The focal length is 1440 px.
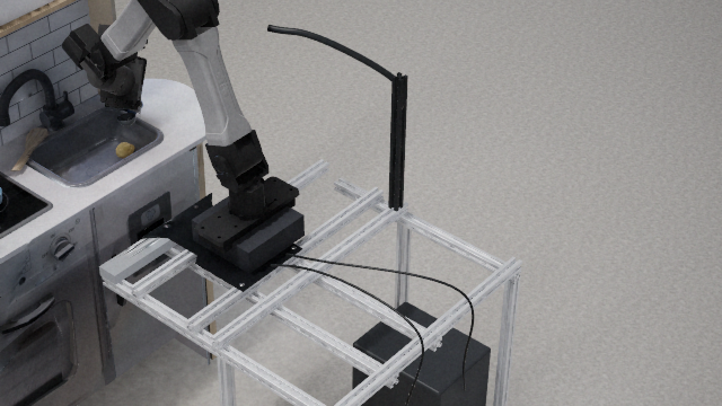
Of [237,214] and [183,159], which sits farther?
[183,159]

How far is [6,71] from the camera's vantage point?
2.676m

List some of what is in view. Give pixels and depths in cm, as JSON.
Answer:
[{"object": "brown wooden spatula", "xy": [31, 141], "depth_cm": 274.3}, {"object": "tap spout", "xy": [29, 76], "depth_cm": 268.6}]

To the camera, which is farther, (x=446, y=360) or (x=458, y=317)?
(x=446, y=360)

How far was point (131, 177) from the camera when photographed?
266.5 cm

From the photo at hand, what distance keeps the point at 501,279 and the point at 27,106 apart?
974 millimetres

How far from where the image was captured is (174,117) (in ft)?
9.262

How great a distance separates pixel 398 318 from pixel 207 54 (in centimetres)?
54.8

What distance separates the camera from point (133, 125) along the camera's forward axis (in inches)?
110.87

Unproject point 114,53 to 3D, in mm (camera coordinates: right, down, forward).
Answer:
(-430, -261, 2508)

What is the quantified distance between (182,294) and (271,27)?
71.7 centimetres

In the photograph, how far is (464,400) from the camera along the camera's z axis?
8.692ft

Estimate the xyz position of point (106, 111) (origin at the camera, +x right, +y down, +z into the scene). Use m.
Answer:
(-0.502, -0.181, 2.835)

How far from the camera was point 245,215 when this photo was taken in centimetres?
248.7

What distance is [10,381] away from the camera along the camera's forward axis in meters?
2.649

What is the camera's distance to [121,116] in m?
2.769

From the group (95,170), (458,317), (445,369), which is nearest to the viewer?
(458,317)

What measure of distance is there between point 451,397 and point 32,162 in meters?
0.894
